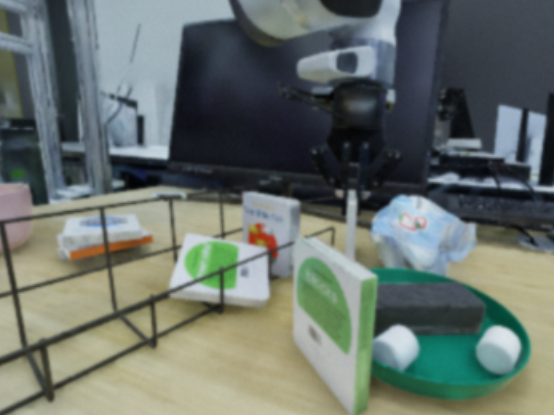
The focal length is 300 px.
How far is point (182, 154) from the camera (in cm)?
86.8
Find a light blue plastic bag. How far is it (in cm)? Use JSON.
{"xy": [396, 230], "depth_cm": 43.3}
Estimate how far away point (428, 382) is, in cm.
20.7
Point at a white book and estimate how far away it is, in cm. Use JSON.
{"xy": [75, 254], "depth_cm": 38.9}
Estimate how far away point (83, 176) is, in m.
1.37
